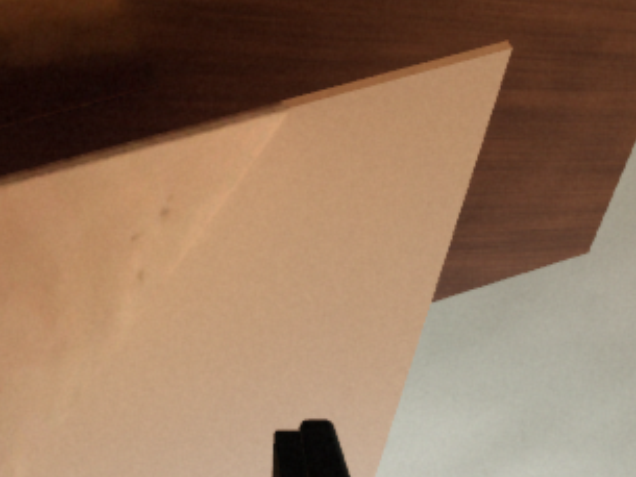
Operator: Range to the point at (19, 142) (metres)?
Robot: 1.56 m
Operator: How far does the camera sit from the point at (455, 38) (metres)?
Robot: 1.83 m
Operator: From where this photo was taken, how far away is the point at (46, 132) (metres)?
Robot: 1.57 m
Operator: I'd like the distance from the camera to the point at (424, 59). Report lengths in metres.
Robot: 1.83 m
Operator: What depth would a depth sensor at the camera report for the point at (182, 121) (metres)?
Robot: 1.68 m
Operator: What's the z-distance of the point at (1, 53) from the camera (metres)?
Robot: 1.45 m
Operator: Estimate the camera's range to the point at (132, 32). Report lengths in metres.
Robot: 1.53 m
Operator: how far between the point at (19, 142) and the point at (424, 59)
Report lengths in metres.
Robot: 0.54 m
